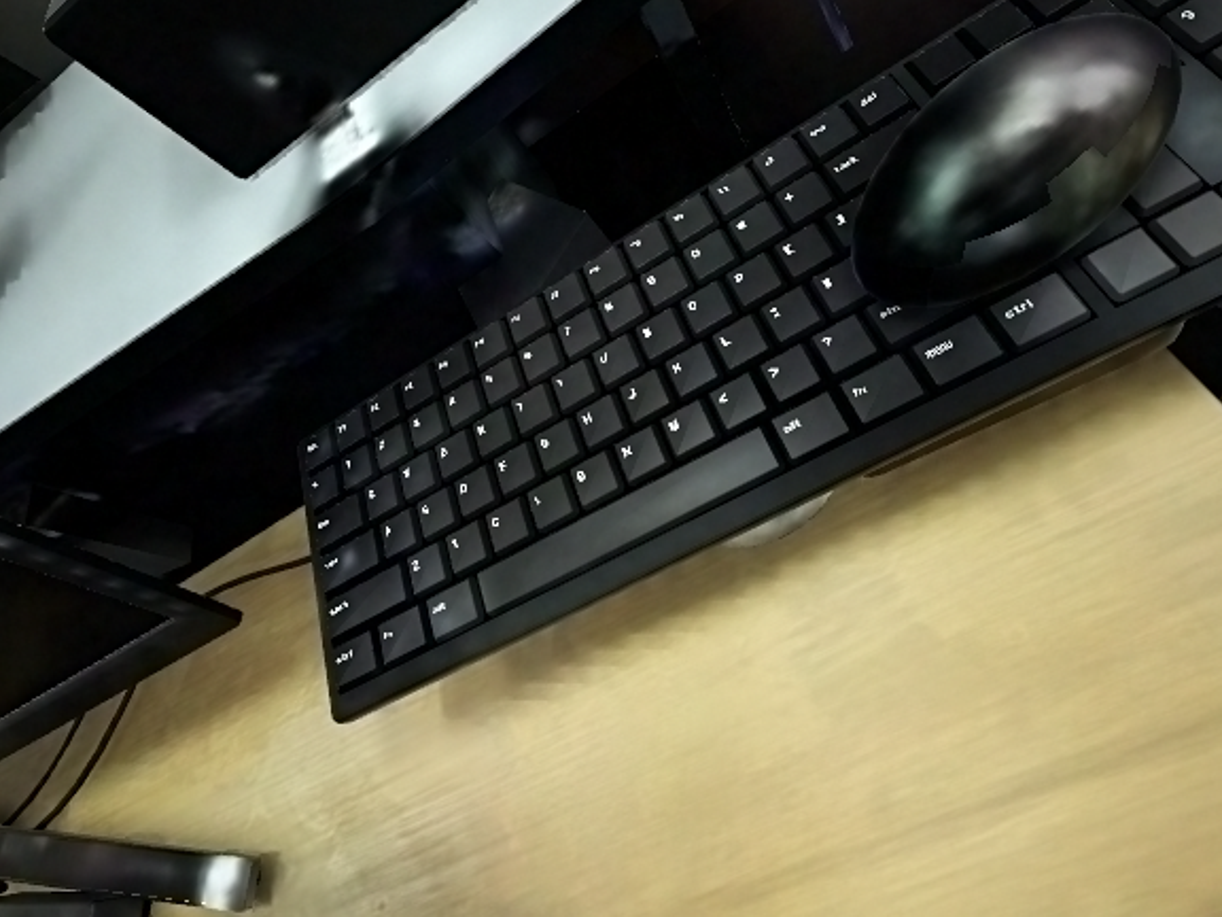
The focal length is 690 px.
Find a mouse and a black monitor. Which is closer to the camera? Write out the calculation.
Mouse: at (1057, 147), depth ≈ 17.7 cm
Black monitor: at (15, 603), depth ≈ 26.4 cm
Depths: 17.7 < 26.4
Closer to the camera: mouse
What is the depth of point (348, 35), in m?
0.63
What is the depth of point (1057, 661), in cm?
21.9
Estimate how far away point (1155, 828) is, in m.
0.19
